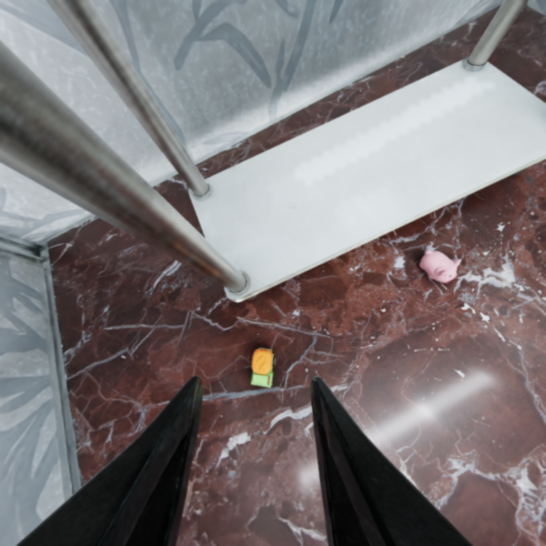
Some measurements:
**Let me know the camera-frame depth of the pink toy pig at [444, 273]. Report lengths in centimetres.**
approx. 25.8 centimeters

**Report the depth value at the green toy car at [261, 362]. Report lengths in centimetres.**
approx. 25.0 centimeters

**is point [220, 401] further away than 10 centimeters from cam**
yep

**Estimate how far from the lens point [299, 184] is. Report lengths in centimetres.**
approx. 28.3 centimeters

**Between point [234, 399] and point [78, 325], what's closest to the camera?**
point [234, 399]

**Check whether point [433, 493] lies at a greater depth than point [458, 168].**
nope

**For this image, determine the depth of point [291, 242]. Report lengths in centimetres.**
approx. 25.9 centimeters

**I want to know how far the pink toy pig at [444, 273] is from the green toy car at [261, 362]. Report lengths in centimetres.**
approx. 26.3 centimeters

